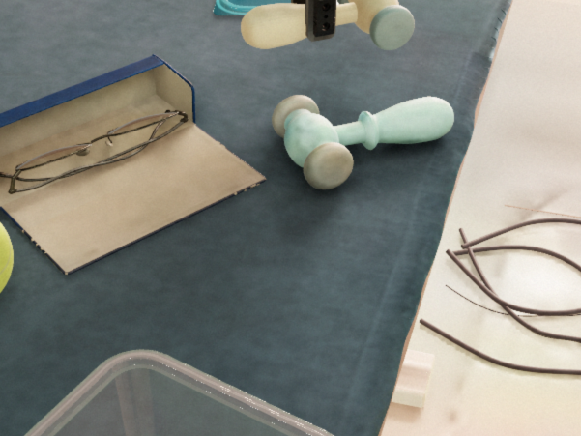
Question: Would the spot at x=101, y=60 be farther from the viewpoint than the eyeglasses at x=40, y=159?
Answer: yes

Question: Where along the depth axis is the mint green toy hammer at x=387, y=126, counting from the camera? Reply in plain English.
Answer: 801 millimeters from the camera.

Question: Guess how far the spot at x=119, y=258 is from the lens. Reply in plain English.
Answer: The spot at x=119, y=258 sits about 728 millimeters away.

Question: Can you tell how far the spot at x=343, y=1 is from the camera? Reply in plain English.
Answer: Its depth is about 884 millimeters.

